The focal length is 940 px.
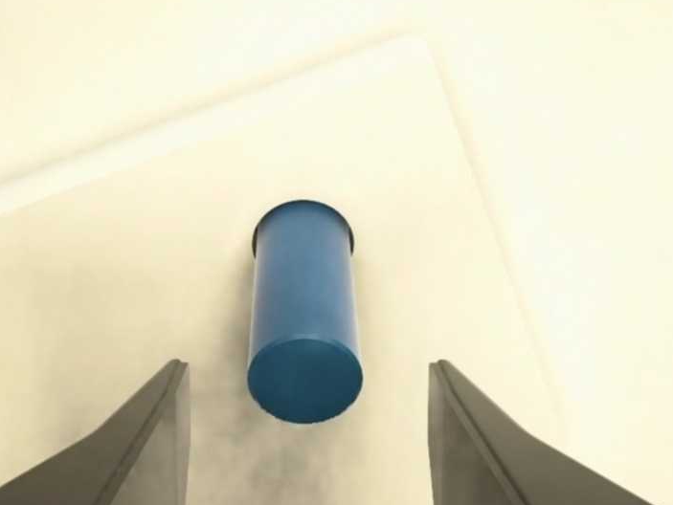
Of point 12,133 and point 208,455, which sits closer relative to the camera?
point 12,133

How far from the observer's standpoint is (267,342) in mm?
126

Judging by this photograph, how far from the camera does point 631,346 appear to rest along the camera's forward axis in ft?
0.628

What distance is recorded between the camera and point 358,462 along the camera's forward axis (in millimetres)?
186

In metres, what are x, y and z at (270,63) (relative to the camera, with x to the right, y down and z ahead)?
(-0.011, -0.032, 0.157)

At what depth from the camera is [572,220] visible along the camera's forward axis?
176mm

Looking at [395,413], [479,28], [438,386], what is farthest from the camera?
[395,413]

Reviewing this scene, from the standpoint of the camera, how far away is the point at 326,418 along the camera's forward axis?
5.22 inches

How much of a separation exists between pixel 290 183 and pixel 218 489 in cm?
7.1

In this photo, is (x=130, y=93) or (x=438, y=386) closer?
(x=438, y=386)

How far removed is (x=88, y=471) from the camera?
9.2 cm

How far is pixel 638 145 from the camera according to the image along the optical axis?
16.8 centimetres

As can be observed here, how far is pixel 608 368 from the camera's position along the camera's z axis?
19.4 centimetres

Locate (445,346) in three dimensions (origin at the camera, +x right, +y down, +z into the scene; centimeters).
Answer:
(2.0, 1.7, 17.2)

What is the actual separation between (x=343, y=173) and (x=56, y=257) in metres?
0.051

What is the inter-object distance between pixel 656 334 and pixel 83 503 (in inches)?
5.36

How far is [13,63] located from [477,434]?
0.331 feet
